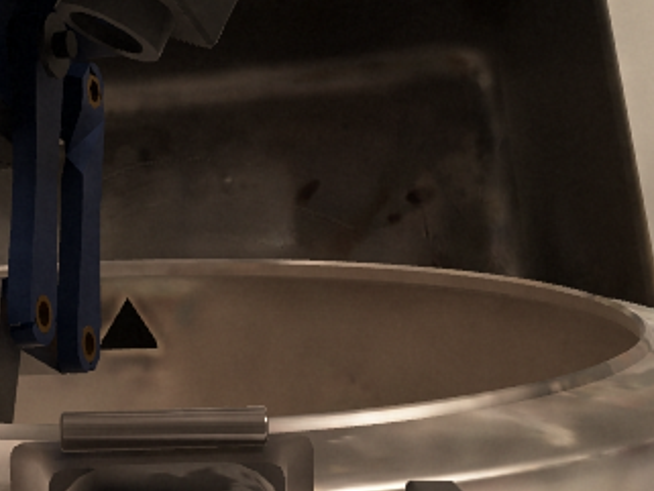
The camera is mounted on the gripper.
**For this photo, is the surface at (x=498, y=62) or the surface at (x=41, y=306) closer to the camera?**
surface at (x=41, y=306)

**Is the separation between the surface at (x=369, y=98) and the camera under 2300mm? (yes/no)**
Yes

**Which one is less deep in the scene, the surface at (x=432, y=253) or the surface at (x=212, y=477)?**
surface at (x=212, y=477)

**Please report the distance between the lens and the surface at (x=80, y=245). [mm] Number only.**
256

